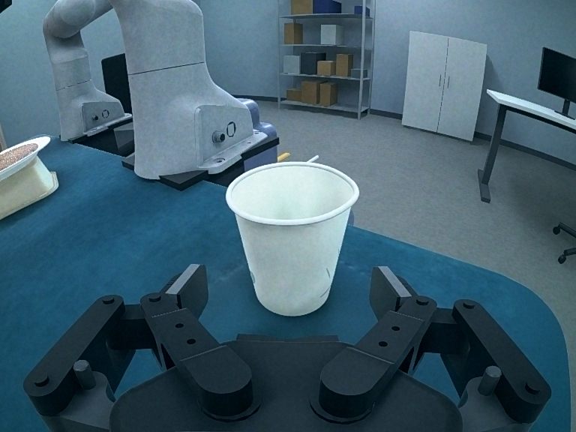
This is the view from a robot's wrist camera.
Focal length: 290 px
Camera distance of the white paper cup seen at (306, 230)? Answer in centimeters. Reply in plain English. The white paper cup seen at (306, 230) lies at roughly 14.0cm from the camera.
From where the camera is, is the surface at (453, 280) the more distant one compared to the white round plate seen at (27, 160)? no
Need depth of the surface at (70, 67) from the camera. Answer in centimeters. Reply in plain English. The image puts the surface at (70, 67) at a depth of 51.4cm.
